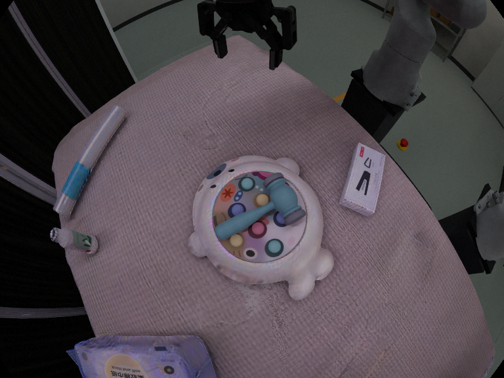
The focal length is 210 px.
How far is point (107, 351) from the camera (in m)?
0.185
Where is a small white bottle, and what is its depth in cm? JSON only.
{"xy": [81, 239], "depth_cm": 29.0}
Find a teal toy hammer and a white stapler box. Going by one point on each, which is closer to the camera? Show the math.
Teal toy hammer: at (292, 212), depth ~ 26.5 cm
White stapler box: at (365, 165), depth ~ 34.6 cm
Compare the depths: 26.5 < 34.6
Closer to the camera: teal toy hammer
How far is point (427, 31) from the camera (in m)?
0.230
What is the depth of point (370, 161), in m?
0.348
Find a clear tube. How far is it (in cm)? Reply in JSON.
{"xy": [108, 126], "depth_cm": 39.9}
